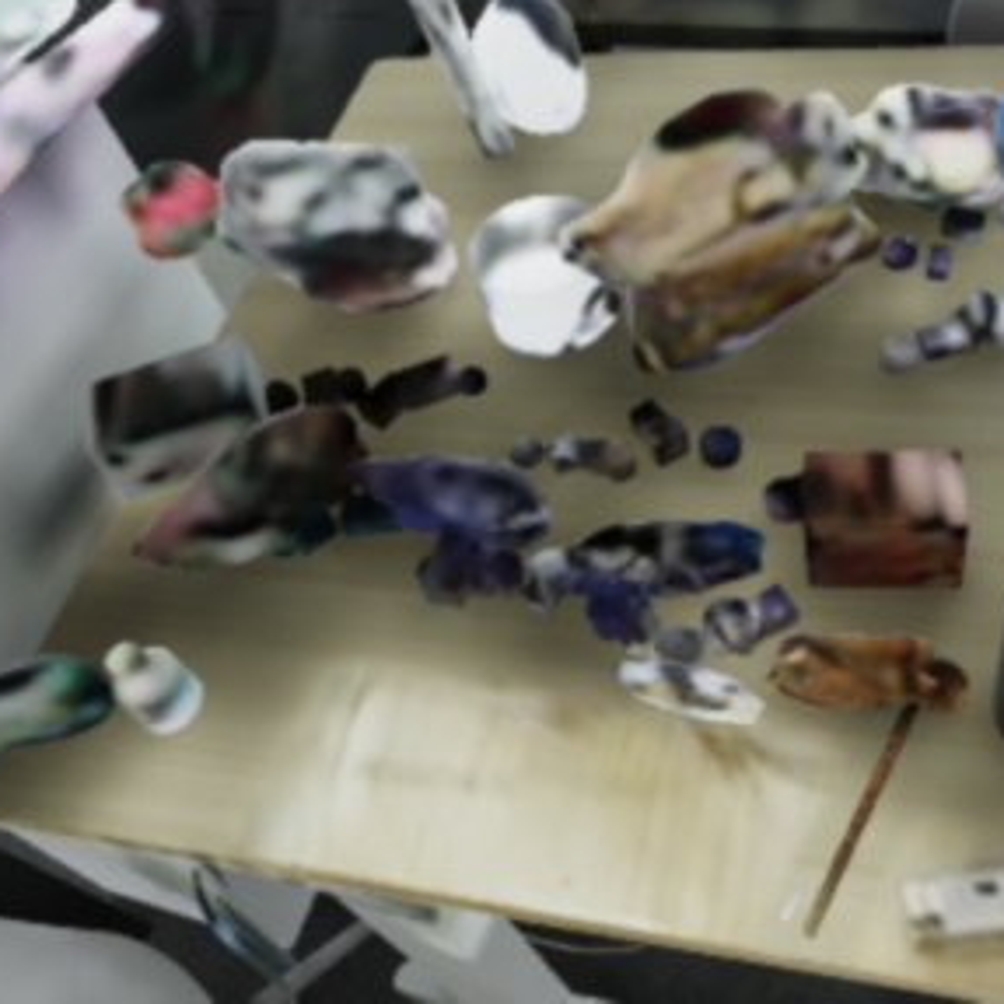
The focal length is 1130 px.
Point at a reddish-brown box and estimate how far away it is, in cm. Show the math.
Pixel: (883, 498)
Opposite edges: (801, 519), (968, 519)
Span in the image = 968 − 801 = 167 px
Physical span ≈ 8.2 cm
Distance from the camera = focal length × physical span ÷ span in the image = 1130 × 8.2 ÷ 167 = 55.5 cm
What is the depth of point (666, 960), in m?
1.240
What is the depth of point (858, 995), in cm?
118.9
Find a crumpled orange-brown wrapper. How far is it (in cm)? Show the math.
Pixel: (855, 683)
Opposite edges: (773, 671), (923, 671)
Span in the image = 923 − 773 = 150 px
Physical span ≈ 7.4 cm
Distance from the camera = focal length × physical span ÷ span in the image = 1130 × 7.4 ÷ 150 = 55.7 cm
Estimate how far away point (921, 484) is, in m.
0.582
